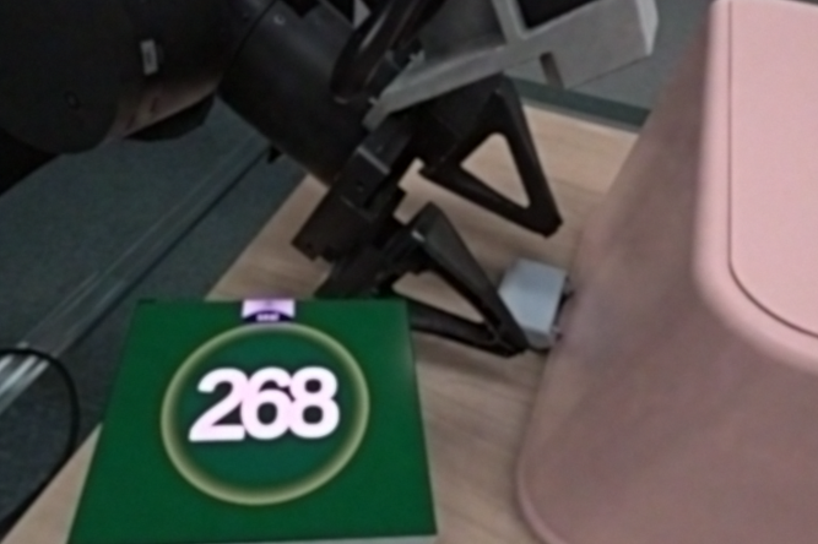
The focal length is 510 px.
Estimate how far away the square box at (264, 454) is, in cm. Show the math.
Physical size ~ 8.2 cm
Edge pixels: (92, 456), (426, 454)
Apparent size = sqrt((426 - 92)**2 + (456 - 454)**2) = 334 px
Distance = focal length * physical size / apparent size = 510 * 8.2 / 334 = 12.5 cm
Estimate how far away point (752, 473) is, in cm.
11.9
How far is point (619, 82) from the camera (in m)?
1.740
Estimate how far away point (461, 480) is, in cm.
20.5
